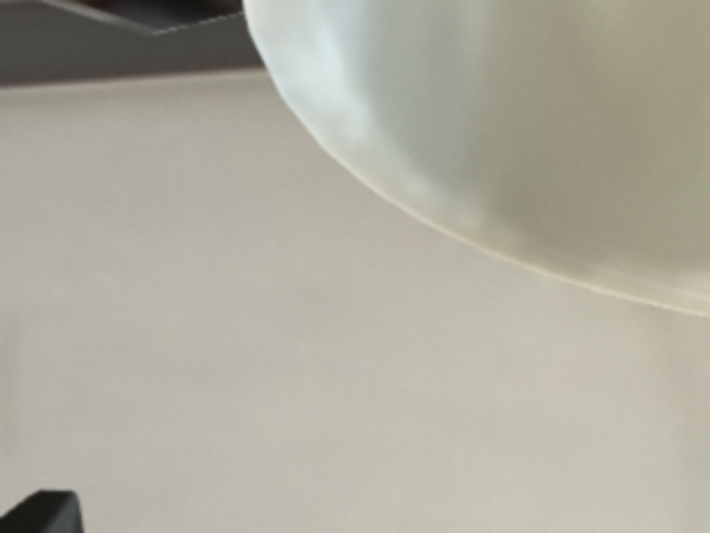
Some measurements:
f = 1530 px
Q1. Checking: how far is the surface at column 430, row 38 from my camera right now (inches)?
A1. Roughly 5.8 inches.

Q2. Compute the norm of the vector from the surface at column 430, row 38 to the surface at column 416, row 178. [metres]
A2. Approximately 0.014 metres.

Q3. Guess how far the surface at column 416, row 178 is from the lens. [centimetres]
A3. I'd estimate 14.8 centimetres.

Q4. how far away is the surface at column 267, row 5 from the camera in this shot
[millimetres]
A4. Somewhere near 101 millimetres.

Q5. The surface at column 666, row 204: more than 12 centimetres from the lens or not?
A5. Yep.

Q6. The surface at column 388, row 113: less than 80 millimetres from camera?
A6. Nope.

